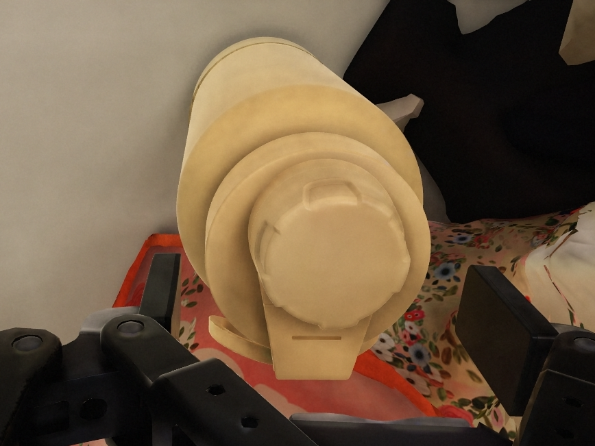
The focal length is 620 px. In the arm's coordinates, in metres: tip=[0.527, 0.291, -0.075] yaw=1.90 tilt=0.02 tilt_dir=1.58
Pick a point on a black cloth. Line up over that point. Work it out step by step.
Black cloth: at (547, 132)
Going straight down, the gripper lands at: (315, 271)
Error right in the picture ~ 0.155 m
Error up in the picture ~ 0.008 m
Picture right, in the arm's axes = (cos(yaw), sin(yaw)) = (cos(1.90), sin(1.90)) = (-0.323, 0.946)
Picture up, in the arm's axes = (-sin(yaw), cos(yaw)) = (-0.946, -0.323)
Move = error right * picture right + error up * picture up = 0.155 * (-0.323, 0.946) + 0.008 * (-0.946, -0.323) = (-0.058, 0.144) m
Goal = tip + move = (0.527, 0.291) + (-0.058, 0.144) = (0.469, 0.435) m
Length of the move = sqrt((-0.058)**2 + 0.144**2) = 0.155 m
Lined up before the move (within 0.02 m)? 0.155 >= 0.02, so no
